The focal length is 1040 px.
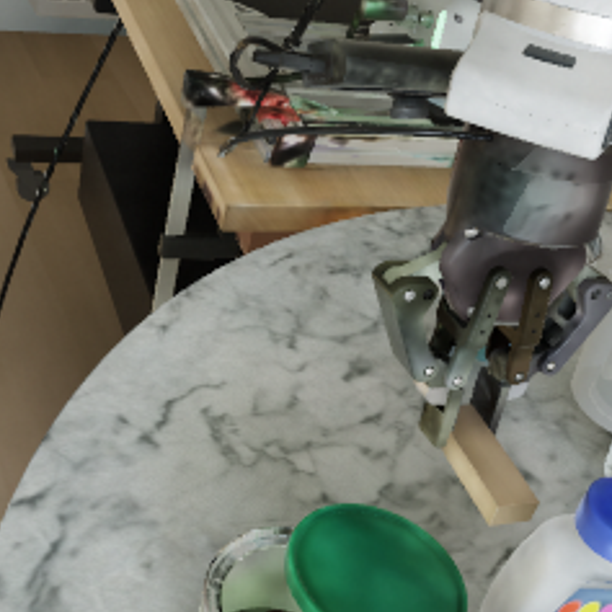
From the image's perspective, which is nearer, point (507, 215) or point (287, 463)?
point (507, 215)

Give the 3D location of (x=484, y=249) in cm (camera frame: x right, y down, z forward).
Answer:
(8.4, -2.6, 48.7)

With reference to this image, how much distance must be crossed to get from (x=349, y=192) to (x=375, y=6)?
0.224m

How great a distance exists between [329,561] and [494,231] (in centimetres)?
16.7

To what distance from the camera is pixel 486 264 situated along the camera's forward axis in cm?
49.2

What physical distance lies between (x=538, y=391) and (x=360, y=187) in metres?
0.315

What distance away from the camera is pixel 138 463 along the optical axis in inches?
23.12

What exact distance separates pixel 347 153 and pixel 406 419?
38.3cm

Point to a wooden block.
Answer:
[504,486]

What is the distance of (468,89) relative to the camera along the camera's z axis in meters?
0.403

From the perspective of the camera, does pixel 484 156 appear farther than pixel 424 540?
No

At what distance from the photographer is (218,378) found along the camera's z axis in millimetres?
662

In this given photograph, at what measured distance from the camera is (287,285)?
763 millimetres

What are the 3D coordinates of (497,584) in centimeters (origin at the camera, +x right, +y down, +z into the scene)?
(9.1, 13.3, 48.6)

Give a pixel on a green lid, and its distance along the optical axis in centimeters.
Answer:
(388, 571), 47.3 centimeters

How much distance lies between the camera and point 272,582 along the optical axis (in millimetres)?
510

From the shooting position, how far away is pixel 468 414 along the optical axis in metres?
0.552

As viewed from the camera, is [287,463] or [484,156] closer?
[484,156]

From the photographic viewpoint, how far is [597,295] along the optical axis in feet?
1.717
